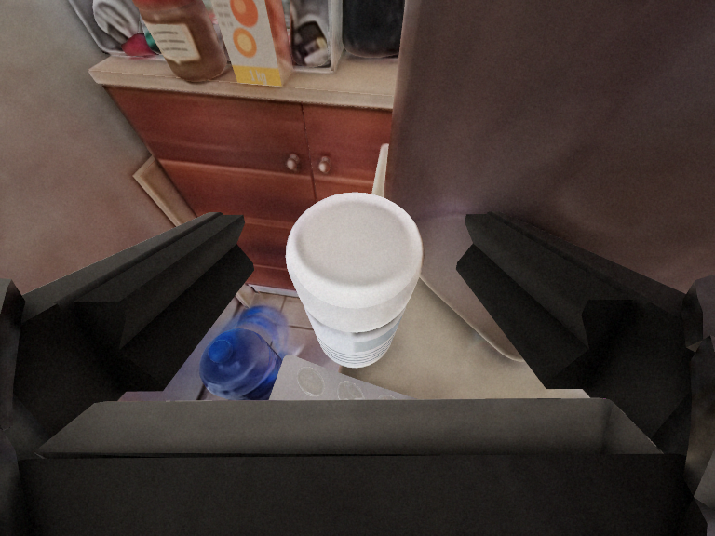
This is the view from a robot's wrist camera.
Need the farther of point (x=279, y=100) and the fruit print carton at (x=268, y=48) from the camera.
point (x=279, y=100)

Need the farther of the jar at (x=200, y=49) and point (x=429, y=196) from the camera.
jar at (x=200, y=49)

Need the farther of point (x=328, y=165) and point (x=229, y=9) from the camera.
point (x=328, y=165)

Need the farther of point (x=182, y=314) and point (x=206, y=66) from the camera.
point (x=206, y=66)

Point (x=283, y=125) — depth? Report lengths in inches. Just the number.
17.4

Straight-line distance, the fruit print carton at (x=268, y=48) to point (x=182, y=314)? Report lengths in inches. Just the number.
16.8

